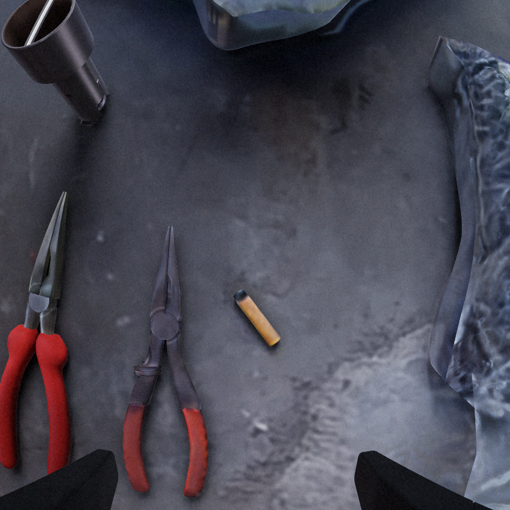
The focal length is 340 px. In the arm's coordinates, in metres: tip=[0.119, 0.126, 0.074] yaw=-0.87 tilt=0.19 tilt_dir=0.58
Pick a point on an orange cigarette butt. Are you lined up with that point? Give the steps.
Orange cigarette butt: at (271, 332)
Going straight down, the gripper lands at: (232, 374)
Gap right in the picture: about 0.022 m
Gap up in the picture: about 0.026 m
Picture right, in the arm's axes = (cos(yaw), sin(yaw)) = (cos(-0.87), sin(-0.87)) = (0.645, -0.764)
Picture up, in the arm's axes = (-sin(yaw), cos(yaw)) = (0.764, 0.645)
Move = gap right * picture right + gap up * picture up = 0.022 * (0.645, -0.764) + 0.026 * (0.764, 0.645) = (0.034, 0.000) m
Goal = tip + move = (0.119, 0.126) + (0.034, 0.000) = (0.153, 0.126) m
Distance to move = sqrt(0.034^2 + 0.000^2) = 0.034 m
Lined up (within 0.02 m)? 0.034 >= 0.02, so no
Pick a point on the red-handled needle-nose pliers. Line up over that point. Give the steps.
Red-handled needle-nose pliers: at (160, 326)
Going straight down, the gripper lands at: (232, 374)
Gap right in the picture: about -0.041 m
Gap up in the picture: about 0.029 m
Picture right, in the arm's axes = (cos(yaw), sin(yaw)) = (cos(-0.87), sin(-0.87)) = (0.645, -0.764)
Picture up, in the arm's axes = (-sin(yaw), cos(yaw)) = (0.764, 0.645)
Move = gap right * picture right + gap up * picture up = -0.041 * (0.645, -0.764) + 0.029 * (0.764, 0.645) = (-0.004, 0.050) m
Goal = tip + move = (0.119, 0.126) + (-0.004, 0.050) = (0.115, 0.176) m
Distance to move = sqrt((-0.004)^2 + 0.050^2) = 0.050 m
Lined up to begin with (within 0.02 m)? 0.050 >= 0.02, so no
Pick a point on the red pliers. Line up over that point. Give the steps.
Red pliers: at (30, 343)
Going straight down, the gripper lands at: (232, 374)
Gap right in the picture: about -0.125 m
Gap up in the picture: about 0.013 m
Picture right, in the arm's axes = (cos(yaw), sin(yaw)) = (cos(-0.87), sin(-0.87)) = (0.645, -0.764)
Picture up, in the arm's axes = (-sin(yaw), cos(yaw)) = (0.764, 0.645)
Move = gap right * picture right + gap up * picture up = -0.125 * (0.645, -0.764) + 0.013 * (0.764, 0.645) = (-0.071, 0.104) m
Goal = tip + move = (0.119, 0.126) + (-0.071, 0.104) = (0.048, 0.230) m
Distance to move = sqrt((-0.071)^2 + 0.104^2) = 0.126 m
Lined up to begin with (within 0.02 m)? 0.126 >= 0.02, so no
